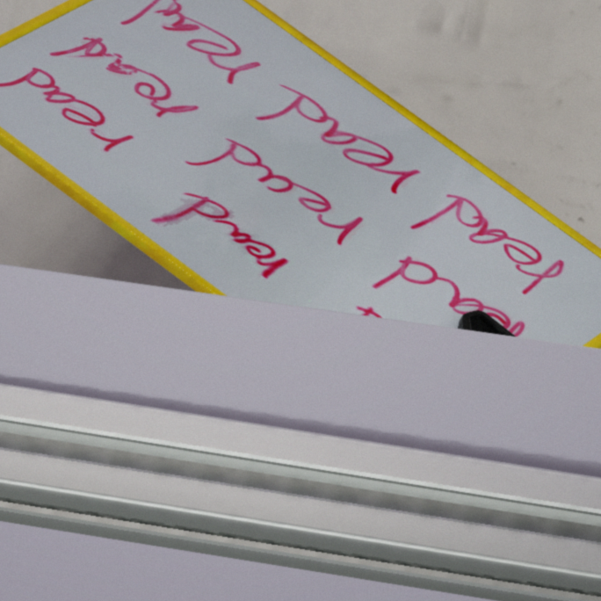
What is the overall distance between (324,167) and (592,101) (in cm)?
25.6

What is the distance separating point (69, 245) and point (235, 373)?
1.050 m

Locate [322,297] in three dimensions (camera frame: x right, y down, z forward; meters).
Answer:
(0.010, -0.001, 1.992)

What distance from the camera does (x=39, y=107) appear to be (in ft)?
6.646

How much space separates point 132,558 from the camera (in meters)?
1.352

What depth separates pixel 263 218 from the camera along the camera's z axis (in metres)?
2.023

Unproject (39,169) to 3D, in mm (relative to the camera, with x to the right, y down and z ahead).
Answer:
(-117, -59, 1991)

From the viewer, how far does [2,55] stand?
2047 millimetres

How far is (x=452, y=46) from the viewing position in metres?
2.299

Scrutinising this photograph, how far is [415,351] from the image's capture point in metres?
1.175

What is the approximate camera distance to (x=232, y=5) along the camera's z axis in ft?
7.061

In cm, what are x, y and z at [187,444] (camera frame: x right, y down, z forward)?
(-3.1, 3.9, 122.1)

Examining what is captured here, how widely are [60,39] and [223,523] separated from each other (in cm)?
88.4

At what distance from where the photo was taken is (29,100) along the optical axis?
2027mm

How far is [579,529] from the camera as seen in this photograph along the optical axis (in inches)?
48.00

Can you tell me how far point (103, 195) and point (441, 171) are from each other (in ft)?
0.634

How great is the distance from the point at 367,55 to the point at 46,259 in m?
0.200

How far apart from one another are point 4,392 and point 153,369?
44mm
